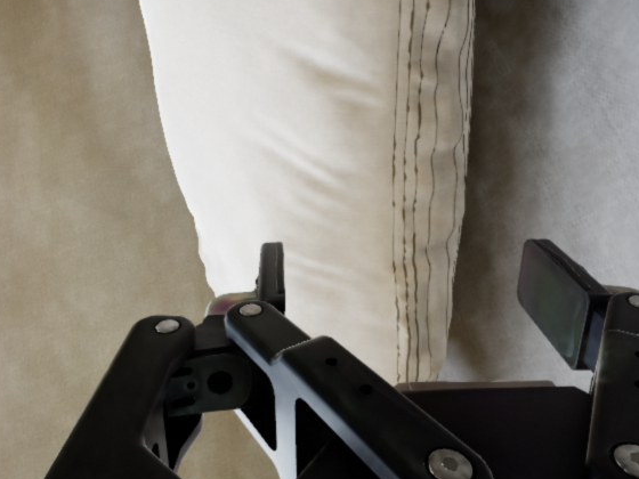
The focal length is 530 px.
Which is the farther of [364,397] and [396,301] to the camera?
[396,301]

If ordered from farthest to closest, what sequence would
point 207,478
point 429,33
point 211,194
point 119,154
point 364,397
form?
1. point 119,154
2. point 207,478
3. point 211,194
4. point 429,33
5. point 364,397

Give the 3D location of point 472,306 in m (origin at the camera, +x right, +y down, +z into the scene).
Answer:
(0.091, 0.039, 0.322)

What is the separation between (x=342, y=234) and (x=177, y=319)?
131 millimetres

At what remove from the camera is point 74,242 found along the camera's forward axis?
0.550 metres

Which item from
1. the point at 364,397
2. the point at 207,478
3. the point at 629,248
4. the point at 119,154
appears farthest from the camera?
the point at 119,154

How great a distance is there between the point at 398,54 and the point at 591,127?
0.085 metres

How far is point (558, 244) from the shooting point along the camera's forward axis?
0.806 feet

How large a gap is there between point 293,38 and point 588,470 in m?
0.166

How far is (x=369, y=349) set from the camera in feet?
0.879

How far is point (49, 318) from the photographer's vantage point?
0.536m

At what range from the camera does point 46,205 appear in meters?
0.561

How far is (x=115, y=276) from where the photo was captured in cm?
53.9

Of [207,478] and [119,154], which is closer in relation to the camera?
[207,478]

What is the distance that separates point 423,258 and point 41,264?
17.93 inches

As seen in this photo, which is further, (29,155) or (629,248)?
(29,155)

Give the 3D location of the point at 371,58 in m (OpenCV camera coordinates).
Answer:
(0.019, -0.065, 0.190)

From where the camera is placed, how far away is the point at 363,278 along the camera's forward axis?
24.8 cm

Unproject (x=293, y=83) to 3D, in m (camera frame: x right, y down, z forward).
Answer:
(-0.010, -0.061, 0.207)

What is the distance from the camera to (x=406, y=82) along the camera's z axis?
0.642 ft

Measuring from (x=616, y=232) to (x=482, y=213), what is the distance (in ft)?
0.261

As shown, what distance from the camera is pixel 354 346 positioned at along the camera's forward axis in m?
0.271

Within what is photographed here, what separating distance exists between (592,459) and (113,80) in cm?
61.1
